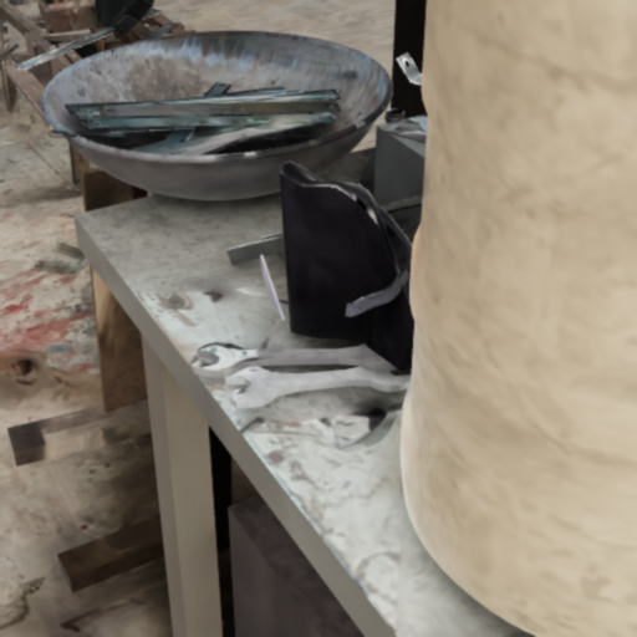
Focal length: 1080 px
the steel bar at column 278, row 241 depth estimate: 0.915 m.
estimated depth of the spot at pixel column 519, row 13: 0.422 m.
the metal strip at column 285, row 106 observed depth: 1.092 m.
real distance the steel bar at column 278, row 241 to the black curved shell at column 320, row 232: 0.103 m.
camera range to the black curved shell at column 320, row 232: 0.818 m.
the silver spanner at column 227, row 362 or the spot at pixel column 173, row 168 farther away: The spot at pixel column 173, row 168.
